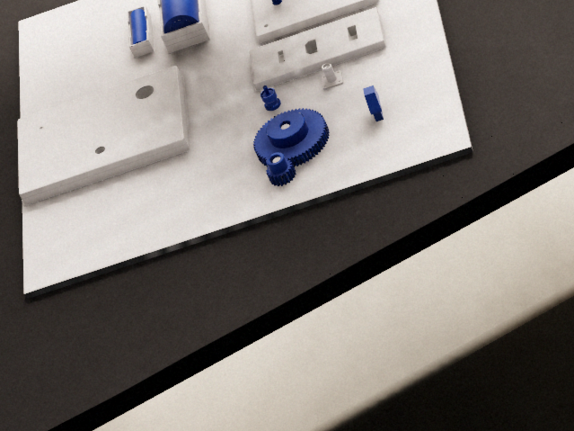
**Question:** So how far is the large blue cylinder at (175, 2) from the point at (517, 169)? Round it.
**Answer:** 0.4 m

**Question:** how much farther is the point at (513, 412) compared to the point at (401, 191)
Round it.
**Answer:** 0.6 m

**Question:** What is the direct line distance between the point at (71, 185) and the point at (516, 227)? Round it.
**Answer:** 0.6 m

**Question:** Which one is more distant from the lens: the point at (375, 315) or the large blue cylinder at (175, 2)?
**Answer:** the point at (375, 315)

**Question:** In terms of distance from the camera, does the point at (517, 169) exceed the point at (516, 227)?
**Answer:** no

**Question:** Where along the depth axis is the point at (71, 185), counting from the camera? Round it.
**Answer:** 2.1 m

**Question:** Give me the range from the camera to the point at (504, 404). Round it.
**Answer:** 2.6 m

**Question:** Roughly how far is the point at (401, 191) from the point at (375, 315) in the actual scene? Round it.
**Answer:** 0.6 m

